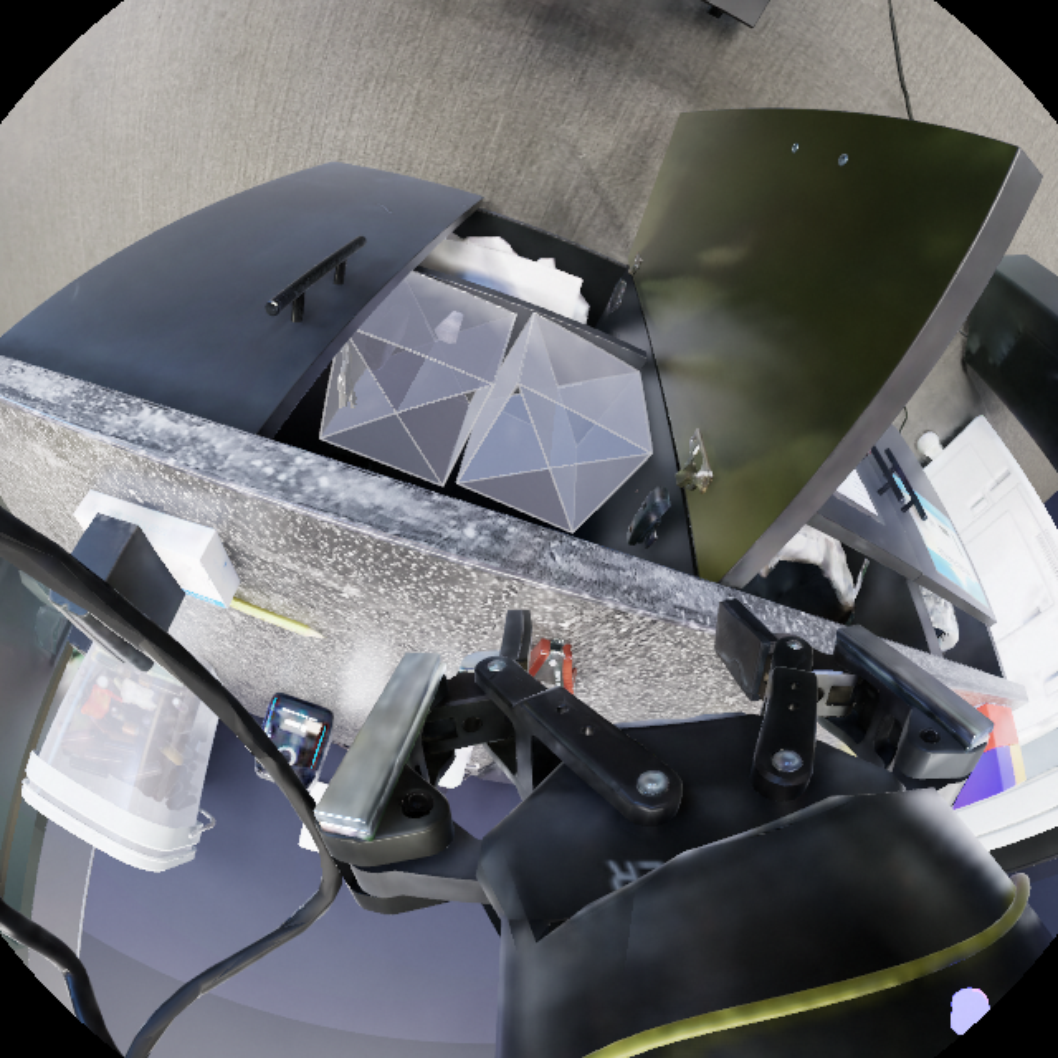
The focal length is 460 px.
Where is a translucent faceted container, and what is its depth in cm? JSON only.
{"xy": [564, 422], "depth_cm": 50.2}
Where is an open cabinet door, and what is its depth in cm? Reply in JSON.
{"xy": [850, 248], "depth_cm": 16.8}
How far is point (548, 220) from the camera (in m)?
0.784
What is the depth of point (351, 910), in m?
0.490
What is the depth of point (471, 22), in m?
0.457
